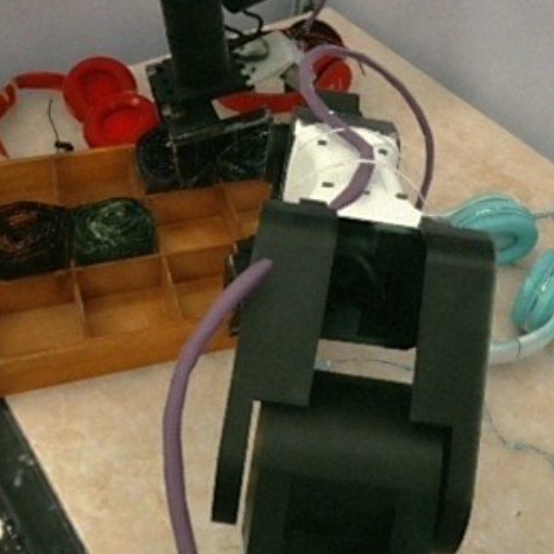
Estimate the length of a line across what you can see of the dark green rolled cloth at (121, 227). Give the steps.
Physical size ≈ 8.2 cm
Edge pixels: (71, 236), (155, 222)
Size in the image = √((155 − 71)² + (236 − 222)²) = 85 px
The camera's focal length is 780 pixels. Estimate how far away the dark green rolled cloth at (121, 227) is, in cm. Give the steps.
Depth = focal length × physical size ÷ size in the image = 780 × 8.2 ÷ 85 = 75.2 cm
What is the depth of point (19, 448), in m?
0.651
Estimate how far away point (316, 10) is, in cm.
79.2
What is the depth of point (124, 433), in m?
0.667
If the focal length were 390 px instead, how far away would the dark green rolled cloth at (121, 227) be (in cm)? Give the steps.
Depth = focal length × physical size ÷ size in the image = 390 × 8.2 ÷ 85 = 37.6 cm
